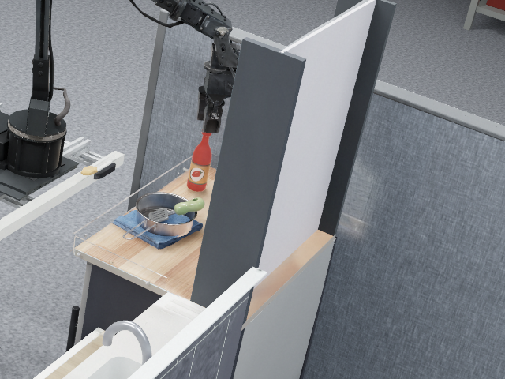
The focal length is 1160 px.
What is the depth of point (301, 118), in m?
1.650
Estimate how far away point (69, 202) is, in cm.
306.9
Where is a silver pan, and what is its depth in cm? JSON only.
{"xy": [158, 229], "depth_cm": 180.4}
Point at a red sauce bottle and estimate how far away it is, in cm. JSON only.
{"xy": [201, 165], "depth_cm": 195.4}
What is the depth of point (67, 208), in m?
3.041
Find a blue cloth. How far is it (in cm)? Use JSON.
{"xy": [151, 239], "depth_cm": 179.3}
